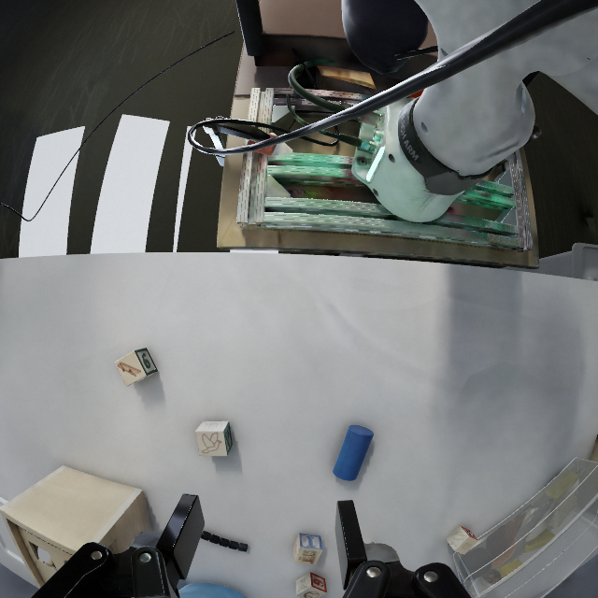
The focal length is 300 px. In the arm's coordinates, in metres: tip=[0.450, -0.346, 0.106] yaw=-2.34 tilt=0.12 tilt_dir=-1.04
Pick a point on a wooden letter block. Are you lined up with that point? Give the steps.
Wooden letter block: pixel (141, 368)
Where the gripper would land: (279, 398)
Gap right in the picture ≈ -0.141 m
Gap up in the picture ≈ 0.033 m
Picture right, in the arm's axes = (cos(yaw), sin(yaw)) = (cos(-2.34), sin(-2.34)) = (-0.696, -0.718)
Picture up, in the arm's axes = (-sin(yaw), cos(yaw)) = (0.718, -0.696)
Move = gap right × picture right + gap up × picture up = -0.141 × (-0.696, -0.718) + 0.033 × (0.718, -0.696) = (0.122, 0.078) m
Target = tip + move = (0.450, -0.346) + (0.122, 0.078) = (0.572, -0.268) m
Distance to move = √(0.122² + 0.078²) = 0.145 m
Lined up (within 0.02 m)? 0.145 ≥ 0.02, so no
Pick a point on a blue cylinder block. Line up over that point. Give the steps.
Blue cylinder block: pixel (353, 438)
Where the gripper would land: (279, 398)
Gap right in the picture ≈ 0.076 m
Gap up in the picture ≈ -0.038 m
Picture right, in the arm's axes = (cos(yaw), sin(yaw)) = (cos(-2.34), sin(-2.34)) = (-0.696, -0.718)
Picture up, in the arm's axes = (-sin(yaw), cos(yaw)) = (0.718, -0.696)
Move = gap right × picture right + gap up × picture up = 0.076 × (-0.696, -0.718) + (-0.038) × (0.718, -0.696) = (-0.080, -0.028) m
Target = tip + move = (0.450, -0.346) + (-0.080, -0.028) = (0.370, -0.374) m
Distance to move = √((-0.080)² + (-0.028)²) = 0.085 m
Lined up before the move (within 0.02 m)? 0.085 ≥ 0.02, so no
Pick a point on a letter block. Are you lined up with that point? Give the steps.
Letter block: pixel (306, 585)
Where the gripper would land: (279, 398)
Gap right in the picture ≈ 0.031 m
Gap up in the picture ≈ -0.279 m
Picture right, in the arm's axes = (cos(yaw), sin(yaw)) = (cos(-2.34), sin(-2.34)) = (-0.696, -0.718)
Picture up, in the arm's axes = (-sin(yaw), cos(yaw)) = (0.718, -0.696)
Move = gap right × picture right + gap up × picture up = 0.031 × (-0.696, -0.718) + (-0.279) × (0.718, -0.696) = (-0.222, 0.172) m
Target = tip + move = (0.450, -0.346) + (-0.222, 0.172) = (0.228, -0.174) m
Distance to move = √((-0.222)² + 0.172²) = 0.281 m
Lined up (within 0.02 m)? 0.281 ≥ 0.02, so no
